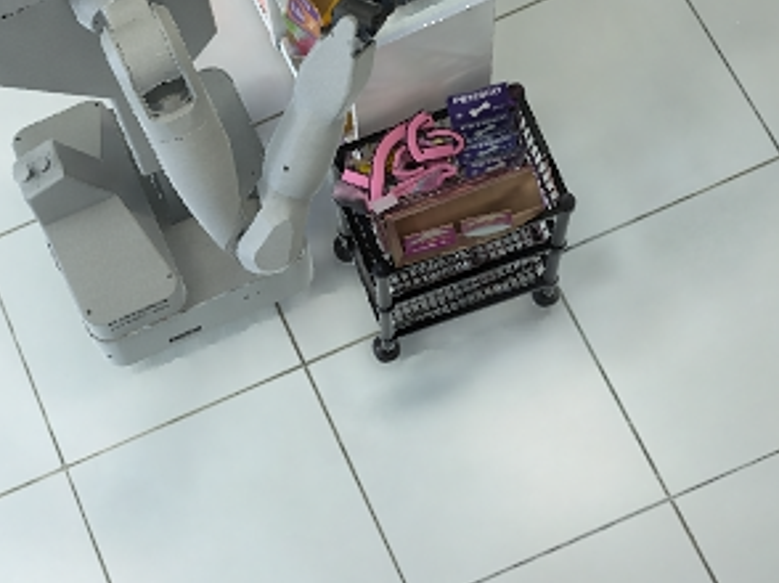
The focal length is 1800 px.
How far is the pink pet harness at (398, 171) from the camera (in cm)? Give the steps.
True size ~ 23.7 cm
Endpoints: (355, 210), (449, 127)
Size in pixels = sqrt((449 - 355)**2 + (210 - 127)**2) = 125 px
Distance = focal length * true size / size in pixels = 1800 * 23.7 / 125 = 341.3 cm
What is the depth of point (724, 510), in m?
3.68
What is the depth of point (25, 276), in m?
4.12
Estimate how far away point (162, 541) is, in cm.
384.3
